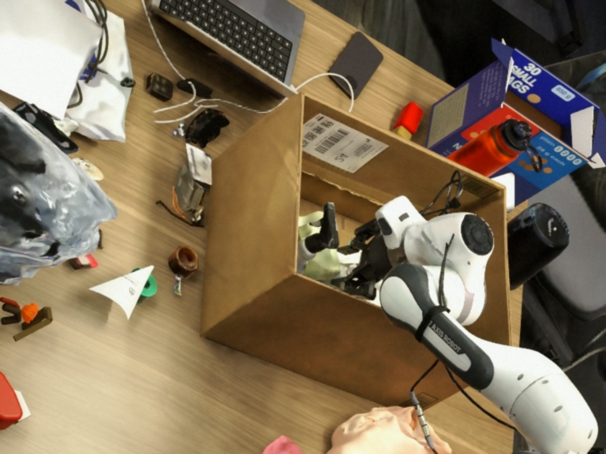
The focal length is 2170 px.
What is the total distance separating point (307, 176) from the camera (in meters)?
3.81

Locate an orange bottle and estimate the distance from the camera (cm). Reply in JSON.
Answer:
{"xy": [484, 146], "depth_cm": 395.7}

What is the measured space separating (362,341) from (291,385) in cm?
15.6

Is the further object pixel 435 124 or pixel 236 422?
pixel 435 124

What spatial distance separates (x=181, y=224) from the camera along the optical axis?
3.68 meters

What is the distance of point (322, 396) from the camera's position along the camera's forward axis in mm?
3715

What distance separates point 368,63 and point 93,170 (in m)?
0.80

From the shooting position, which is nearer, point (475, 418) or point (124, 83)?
point (124, 83)

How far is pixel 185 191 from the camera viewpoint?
3699 mm

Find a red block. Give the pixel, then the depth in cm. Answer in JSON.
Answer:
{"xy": [409, 114], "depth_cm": 412.4}

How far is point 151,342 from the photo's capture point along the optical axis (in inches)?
138.85

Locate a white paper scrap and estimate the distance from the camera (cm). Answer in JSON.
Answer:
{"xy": [132, 285], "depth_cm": 347.0}

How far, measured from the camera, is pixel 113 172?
3634mm

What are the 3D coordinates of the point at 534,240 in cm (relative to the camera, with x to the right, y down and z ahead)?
(42.8, 2.4, 401.2)

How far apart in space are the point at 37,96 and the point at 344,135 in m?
0.53

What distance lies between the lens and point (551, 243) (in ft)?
13.17

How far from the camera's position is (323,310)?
3.52m

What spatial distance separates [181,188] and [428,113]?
70.7cm

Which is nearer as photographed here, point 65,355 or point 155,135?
point 65,355

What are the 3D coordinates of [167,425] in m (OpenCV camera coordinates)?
(-0.216, 0.317, 3.475)
